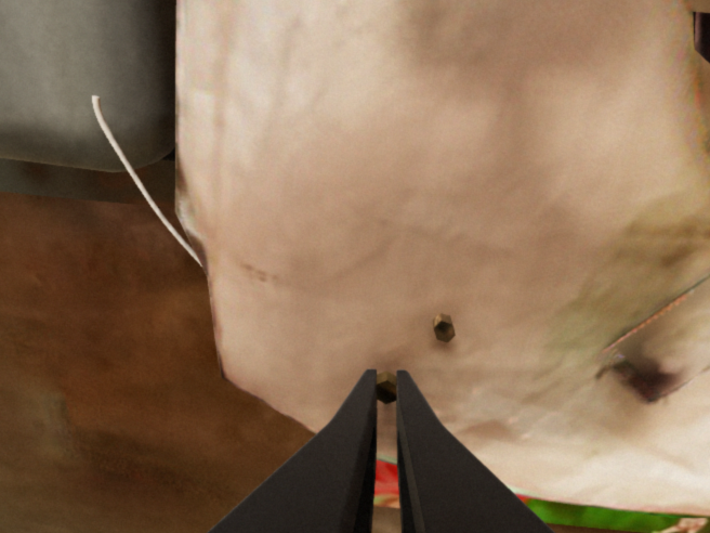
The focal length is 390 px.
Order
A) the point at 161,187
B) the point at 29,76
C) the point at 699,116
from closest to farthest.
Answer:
the point at 699,116 → the point at 29,76 → the point at 161,187

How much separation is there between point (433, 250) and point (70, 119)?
20.6cm

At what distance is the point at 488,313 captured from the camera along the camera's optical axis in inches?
4.15

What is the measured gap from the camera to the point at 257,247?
0.340 ft

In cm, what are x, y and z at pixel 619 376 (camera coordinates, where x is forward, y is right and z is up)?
(11.0, 7.7, -3.2)

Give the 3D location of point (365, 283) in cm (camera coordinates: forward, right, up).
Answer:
(10.5, 0.3, -0.4)

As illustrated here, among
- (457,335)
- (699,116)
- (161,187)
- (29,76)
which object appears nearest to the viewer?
(699,116)

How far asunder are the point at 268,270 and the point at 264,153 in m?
0.031

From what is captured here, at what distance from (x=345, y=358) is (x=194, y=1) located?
0.094 metres

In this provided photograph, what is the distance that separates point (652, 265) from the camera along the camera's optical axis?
0.312ft

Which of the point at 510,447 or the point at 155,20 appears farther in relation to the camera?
the point at 155,20

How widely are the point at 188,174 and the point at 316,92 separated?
0.037 m

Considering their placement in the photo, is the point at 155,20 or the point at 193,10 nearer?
the point at 193,10

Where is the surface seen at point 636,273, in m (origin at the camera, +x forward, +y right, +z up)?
(0.096, 0.072, -0.002)

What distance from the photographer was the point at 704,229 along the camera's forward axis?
3.53 inches

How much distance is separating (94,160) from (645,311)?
0.263 m

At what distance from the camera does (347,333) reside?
0.112 m

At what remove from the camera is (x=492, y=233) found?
0.314 feet

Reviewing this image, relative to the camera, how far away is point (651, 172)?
86 mm

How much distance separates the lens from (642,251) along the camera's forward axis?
0.307 feet

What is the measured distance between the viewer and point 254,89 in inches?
3.43

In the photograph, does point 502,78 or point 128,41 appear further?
point 128,41

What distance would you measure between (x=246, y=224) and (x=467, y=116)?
2.34 inches
